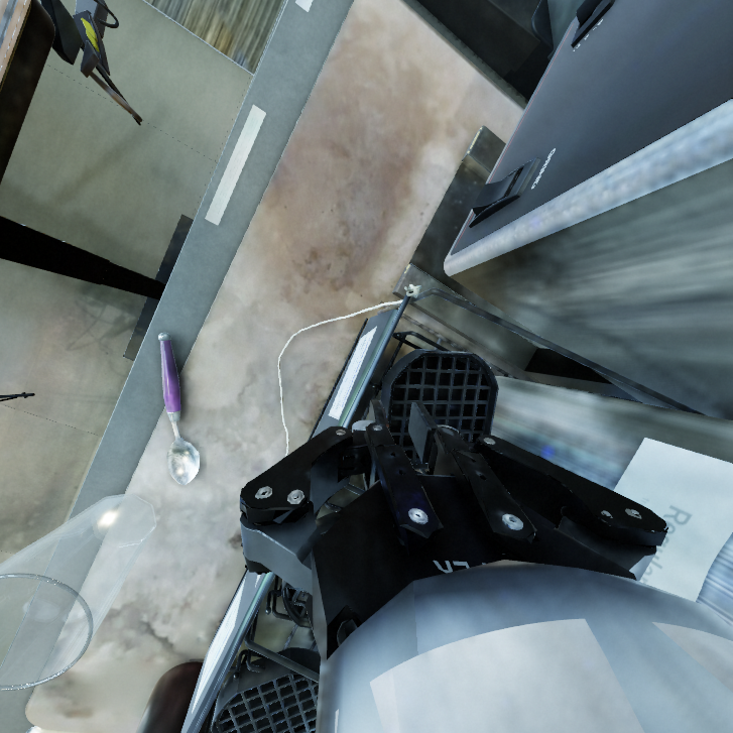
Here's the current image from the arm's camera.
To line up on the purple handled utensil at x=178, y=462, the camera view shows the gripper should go down.
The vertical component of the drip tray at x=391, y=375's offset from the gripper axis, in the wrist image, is 1.5 centimetres up.
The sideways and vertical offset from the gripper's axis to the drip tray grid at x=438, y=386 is 4.6 centimetres right and 0.3 centimetres up.
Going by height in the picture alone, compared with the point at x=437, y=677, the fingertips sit higher.
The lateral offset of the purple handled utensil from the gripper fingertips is 22.6 centimetres left.
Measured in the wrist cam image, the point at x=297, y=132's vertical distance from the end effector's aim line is 24.7 centimetres up.
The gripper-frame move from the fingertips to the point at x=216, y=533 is 19.4 centimetres left, 20.2 centimetres down and 8.8 centimetres forward.
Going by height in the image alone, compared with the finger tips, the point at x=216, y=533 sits lower.
